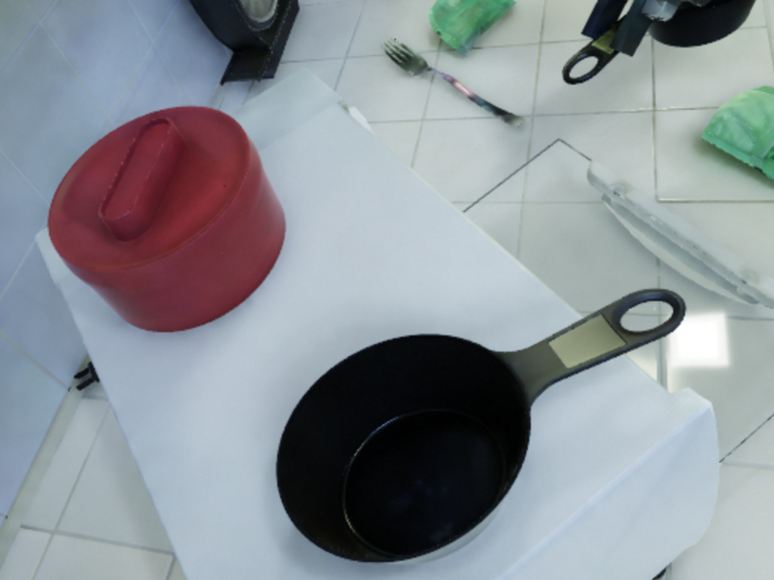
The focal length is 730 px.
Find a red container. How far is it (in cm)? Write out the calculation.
Position in the image: (156, 212)
Edge pixels: (81, 280), (260, 161)
Size in the image = sqrt((260 - 81)^2 + (280 - 161)^2) = 215 px
Real size: about 11.0 cm
Depth = focal length * real size / size in the image = 730 * 11.0 / 215 = 37.3 cm
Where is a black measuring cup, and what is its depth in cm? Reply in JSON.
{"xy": [389, 444], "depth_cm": 32.9}
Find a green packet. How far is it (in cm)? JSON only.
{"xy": [484, 2], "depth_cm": 81.7}
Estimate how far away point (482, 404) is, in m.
0.318
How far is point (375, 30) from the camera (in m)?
0.877
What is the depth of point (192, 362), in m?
0.388
